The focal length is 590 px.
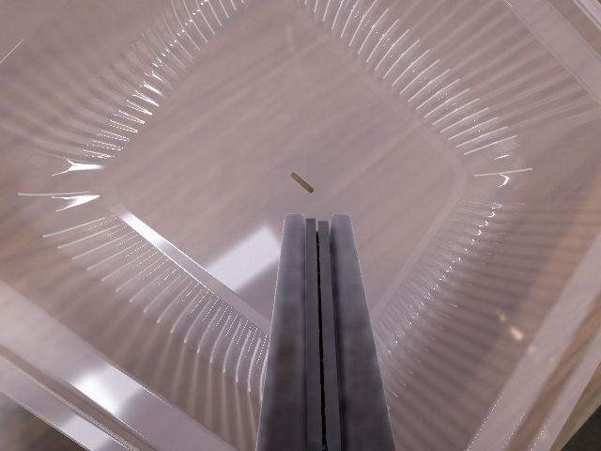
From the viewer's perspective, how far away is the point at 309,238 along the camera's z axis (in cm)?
11.4

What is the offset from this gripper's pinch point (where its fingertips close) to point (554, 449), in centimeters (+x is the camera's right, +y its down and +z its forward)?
(7.6, 6.2, 5.8)

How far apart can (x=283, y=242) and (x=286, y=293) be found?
0.014 meters

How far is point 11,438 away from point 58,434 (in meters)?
0.010

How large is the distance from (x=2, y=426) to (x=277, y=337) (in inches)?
3.35

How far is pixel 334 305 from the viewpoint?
0.102 metres

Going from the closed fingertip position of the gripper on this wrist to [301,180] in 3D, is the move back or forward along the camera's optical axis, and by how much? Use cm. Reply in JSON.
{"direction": "forward", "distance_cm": 3.7}

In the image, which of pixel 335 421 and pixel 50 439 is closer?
pixel 335 421

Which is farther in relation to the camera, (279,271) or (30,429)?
(30,429)

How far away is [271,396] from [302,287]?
2.3cm

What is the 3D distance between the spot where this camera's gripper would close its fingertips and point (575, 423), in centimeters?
11.7

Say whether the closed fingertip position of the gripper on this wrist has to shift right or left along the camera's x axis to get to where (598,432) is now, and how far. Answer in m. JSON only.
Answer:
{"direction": "right", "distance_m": 0.630}

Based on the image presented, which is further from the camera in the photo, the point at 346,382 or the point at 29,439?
the point at 29,439

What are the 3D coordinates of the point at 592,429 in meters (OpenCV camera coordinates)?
(0.618, 0.433, 1.256)

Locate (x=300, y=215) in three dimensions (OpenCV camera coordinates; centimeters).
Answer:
(0.0, -0.2, 11.8)

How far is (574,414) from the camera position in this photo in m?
0.188

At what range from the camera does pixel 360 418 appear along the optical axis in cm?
8.2

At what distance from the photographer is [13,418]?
140mm

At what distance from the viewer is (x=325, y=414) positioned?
0.276ft

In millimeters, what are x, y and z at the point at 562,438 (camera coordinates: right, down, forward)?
(82, 67, 186)

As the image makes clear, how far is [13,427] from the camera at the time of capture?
0.139m

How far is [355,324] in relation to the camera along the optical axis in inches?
3.77

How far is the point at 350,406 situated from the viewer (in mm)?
84

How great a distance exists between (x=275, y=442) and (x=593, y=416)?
1388 millimetres

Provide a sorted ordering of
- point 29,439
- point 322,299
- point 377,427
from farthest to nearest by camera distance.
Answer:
1. point 29,439
2. point 322,299
3. point 377,427

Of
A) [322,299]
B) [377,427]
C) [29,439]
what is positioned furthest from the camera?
[29,439]
